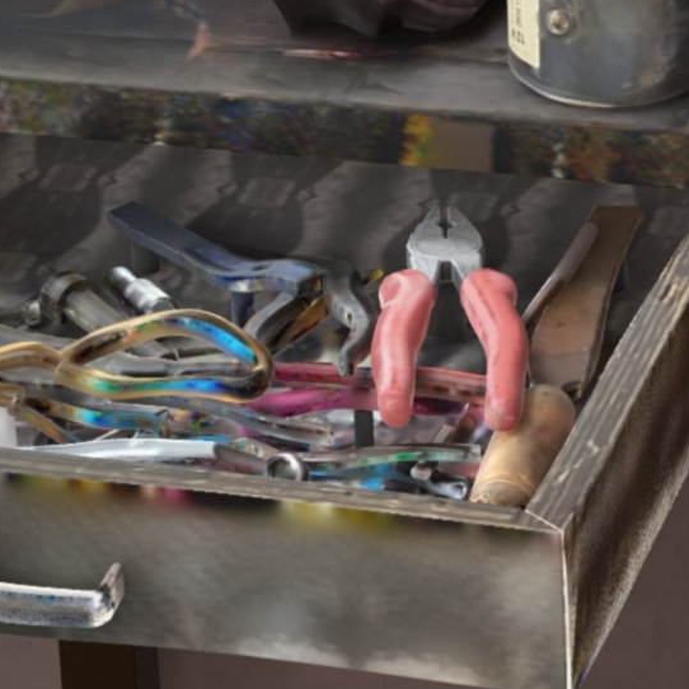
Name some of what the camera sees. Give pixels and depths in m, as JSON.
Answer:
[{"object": "blue pliers", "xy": [317, 273], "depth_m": 1.918}, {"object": "red handled pliers", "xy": [406, 317], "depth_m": 1.865}]

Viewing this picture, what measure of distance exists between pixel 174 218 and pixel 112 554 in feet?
1.12

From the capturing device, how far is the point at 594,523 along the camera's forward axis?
1739 mm

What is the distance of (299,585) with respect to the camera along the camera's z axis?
1.74 metres

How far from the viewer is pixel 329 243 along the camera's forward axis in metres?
2.04

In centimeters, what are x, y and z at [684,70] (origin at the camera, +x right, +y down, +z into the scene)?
(13.7, -11.0, 191.0)

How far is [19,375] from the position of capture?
1.87 m

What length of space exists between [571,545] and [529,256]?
33.2 centimetres

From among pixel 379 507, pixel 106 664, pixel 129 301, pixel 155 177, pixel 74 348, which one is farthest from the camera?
pixel 106 664

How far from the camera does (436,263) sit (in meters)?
1.93

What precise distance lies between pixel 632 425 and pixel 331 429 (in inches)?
4.73

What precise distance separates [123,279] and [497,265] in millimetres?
160

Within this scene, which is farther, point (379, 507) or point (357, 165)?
point (357, 165)

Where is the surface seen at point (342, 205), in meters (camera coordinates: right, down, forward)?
(-0.001, -0.061, 2.076)

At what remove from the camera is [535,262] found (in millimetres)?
2018

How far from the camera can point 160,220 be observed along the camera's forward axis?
6.604 ft

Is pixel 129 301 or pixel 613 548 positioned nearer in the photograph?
pixel 613 548

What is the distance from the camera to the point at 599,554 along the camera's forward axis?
174.8 centimetres
